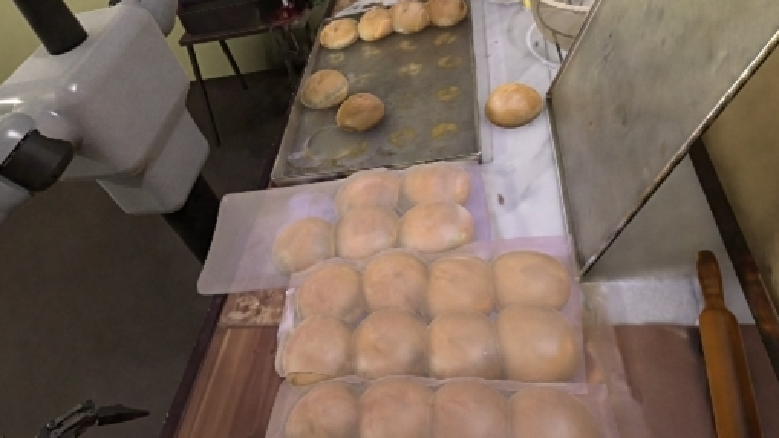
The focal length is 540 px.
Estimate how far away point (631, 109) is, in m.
0.783
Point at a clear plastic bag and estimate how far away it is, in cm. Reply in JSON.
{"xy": [283, 219], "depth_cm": 103.9}
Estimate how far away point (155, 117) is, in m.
1.045
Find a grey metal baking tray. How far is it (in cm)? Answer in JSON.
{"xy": [420, 100], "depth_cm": 126.0}
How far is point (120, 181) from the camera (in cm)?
107.2
